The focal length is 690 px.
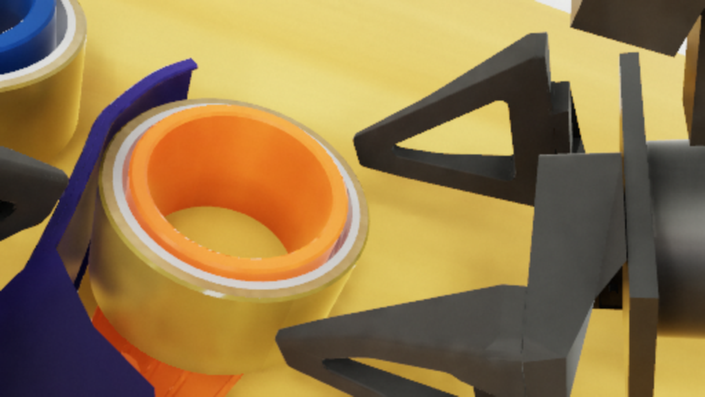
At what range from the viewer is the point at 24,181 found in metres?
0.158

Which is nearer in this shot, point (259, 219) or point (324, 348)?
point (324, 348)

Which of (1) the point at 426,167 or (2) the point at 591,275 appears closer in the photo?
(2) the point at 591,275

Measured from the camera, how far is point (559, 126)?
24.1cm

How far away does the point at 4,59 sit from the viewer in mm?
229

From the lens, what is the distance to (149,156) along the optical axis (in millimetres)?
219

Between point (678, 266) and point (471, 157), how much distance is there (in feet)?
0.349

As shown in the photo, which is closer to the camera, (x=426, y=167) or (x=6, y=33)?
(x=6, y=33)

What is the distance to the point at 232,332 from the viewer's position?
0.211 m

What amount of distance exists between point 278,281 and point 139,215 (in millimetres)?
46

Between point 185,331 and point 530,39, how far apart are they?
14.9 centimetres

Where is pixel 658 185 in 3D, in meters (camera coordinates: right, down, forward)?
(0.080, -0.003, 0.180)

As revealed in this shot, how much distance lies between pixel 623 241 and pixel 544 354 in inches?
1.43

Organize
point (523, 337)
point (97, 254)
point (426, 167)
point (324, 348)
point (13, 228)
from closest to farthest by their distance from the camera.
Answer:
1. point (523, 337)
2. point (13, 228)
3. point (324, 348)
4. point (97, 254)
5. point (426, 167)

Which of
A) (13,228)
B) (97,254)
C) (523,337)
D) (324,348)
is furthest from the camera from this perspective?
(97,254)

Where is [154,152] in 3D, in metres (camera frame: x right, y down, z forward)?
(-0.065, -0.015, 0.225)

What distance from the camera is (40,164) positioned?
0.164 metres

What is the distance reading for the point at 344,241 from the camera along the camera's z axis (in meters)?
0.232

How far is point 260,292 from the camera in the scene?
0.665 feet

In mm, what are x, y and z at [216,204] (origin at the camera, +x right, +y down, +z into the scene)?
(-55, 3, 280)

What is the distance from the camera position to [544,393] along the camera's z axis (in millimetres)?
152

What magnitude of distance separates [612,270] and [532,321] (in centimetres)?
2.4

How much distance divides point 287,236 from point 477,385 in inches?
5.15
